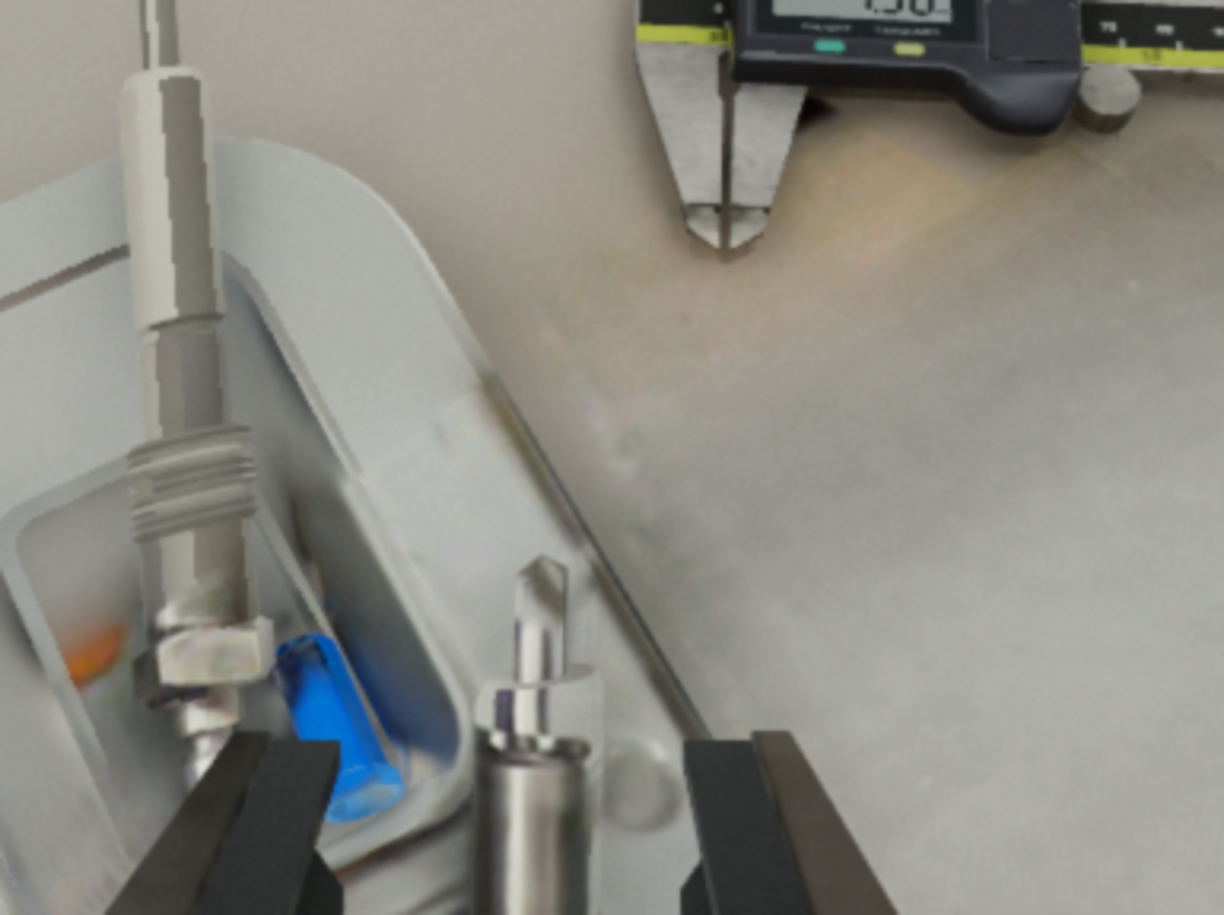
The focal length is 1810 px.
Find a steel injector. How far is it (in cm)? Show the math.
Location: (551, 872)
Edge pixels: (474, 774), (603, 776)
Apparent size = √((603 - 474)² + (776 - 774)²) = 129 px
Actual size ≈ 1.6 cm
Distance = focal length × actual size / apparent size = 1810 × 1.6 / 129 = 22.4 cm
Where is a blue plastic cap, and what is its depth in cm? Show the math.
Location: (364, 779)
Edge pixels: (305, 635), (369, 816)
Apparent size = √((369 - 305)² + (816 - 635)²) = 192 px
Actual size ≈ 2.8 cm
Distance = focal length × actual size / apparent size = 1810 × 2.8 / 192 = 26.4 cm
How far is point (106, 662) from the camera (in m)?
0.278
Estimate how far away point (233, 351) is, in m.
0.279
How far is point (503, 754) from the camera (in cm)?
21.8
